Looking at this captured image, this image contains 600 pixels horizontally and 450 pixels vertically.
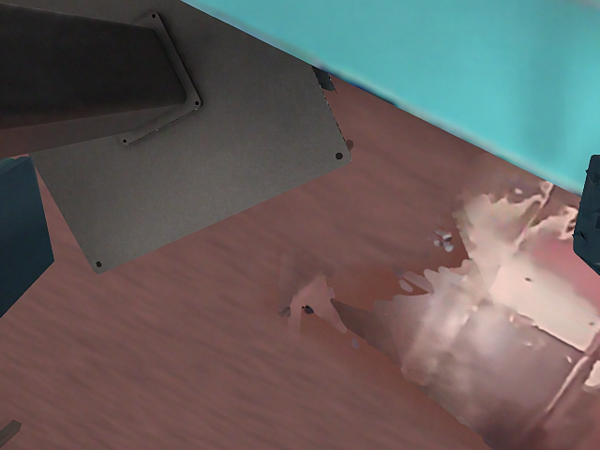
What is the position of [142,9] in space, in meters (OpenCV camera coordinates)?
(-0.271, -0.369, 0.926)

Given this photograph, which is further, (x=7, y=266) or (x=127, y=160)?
(x=127, y=160)

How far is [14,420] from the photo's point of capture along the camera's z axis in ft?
5.307

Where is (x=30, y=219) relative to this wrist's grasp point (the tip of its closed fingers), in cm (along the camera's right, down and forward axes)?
(-4.7, 0.2, -0.5)

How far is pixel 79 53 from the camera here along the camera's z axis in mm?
675

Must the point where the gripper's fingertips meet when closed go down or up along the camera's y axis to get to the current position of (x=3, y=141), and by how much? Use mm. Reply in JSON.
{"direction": "up", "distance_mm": 86}

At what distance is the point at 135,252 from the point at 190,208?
15.3cm

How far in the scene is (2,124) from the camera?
51.8cm

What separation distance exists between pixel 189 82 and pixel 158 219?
26.7 cm

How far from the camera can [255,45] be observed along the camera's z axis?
905mm

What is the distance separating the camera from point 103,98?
687 millimetres

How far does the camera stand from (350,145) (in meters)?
1.017

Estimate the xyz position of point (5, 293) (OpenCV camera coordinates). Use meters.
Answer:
(-0.046, 0.011, 0.084)

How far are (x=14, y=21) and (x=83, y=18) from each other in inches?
5.91

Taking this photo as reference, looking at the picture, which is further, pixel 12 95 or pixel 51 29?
pixel 51 29

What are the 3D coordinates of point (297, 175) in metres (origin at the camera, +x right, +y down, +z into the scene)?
(-0.004, -0.087, 0.951)

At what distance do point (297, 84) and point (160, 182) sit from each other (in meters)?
0.315

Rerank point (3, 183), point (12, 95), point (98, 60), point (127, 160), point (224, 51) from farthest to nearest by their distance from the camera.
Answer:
point (127, 160) > point (224, 51) > point (98, 60) > point (12, 95) > point (3, 183)

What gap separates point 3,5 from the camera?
57.9cm

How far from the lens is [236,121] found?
3.104ft

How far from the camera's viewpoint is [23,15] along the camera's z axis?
0.602m

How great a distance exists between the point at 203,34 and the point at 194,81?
3.14 inches

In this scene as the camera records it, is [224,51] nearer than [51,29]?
No

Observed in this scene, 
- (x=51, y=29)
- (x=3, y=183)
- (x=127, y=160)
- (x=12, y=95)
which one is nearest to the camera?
(x=3, y=183)

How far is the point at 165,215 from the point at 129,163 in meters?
0.116

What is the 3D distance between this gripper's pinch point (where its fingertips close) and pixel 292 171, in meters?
0.859

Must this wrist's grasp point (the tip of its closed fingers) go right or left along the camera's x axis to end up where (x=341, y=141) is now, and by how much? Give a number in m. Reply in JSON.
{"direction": "right", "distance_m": 0.069}
